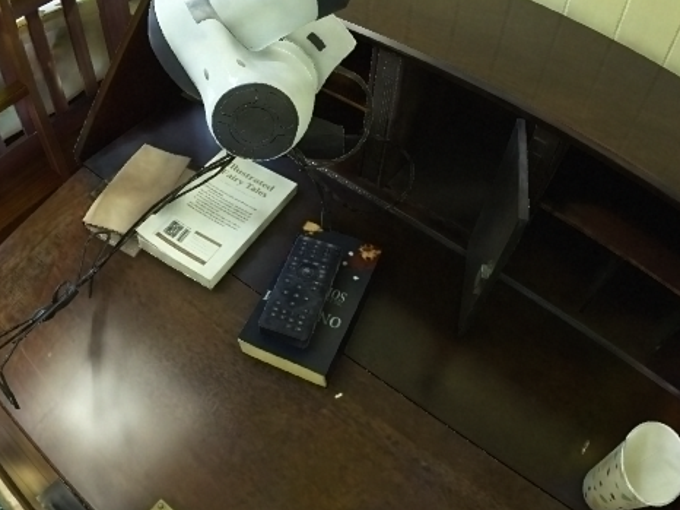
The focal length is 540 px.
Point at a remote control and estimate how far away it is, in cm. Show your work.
Pixel: (294, 288)
Edge pixels: (277, 281), (325, 300)
Apparent size = √((325 − 277)² + (300 − 281)²) = 52 px
Real size ≈ 5.9 cm
Distance = focal length × real size ÷ apparent size = 540 × 5.9 ÷ 52 = 61.3 cm
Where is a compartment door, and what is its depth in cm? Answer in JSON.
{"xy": [510, 184], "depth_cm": 51.4}
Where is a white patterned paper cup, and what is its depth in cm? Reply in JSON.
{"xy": [635, 484], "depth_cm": 48.0}
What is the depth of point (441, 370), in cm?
60.6
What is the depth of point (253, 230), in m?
0.71
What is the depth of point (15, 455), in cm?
132.3
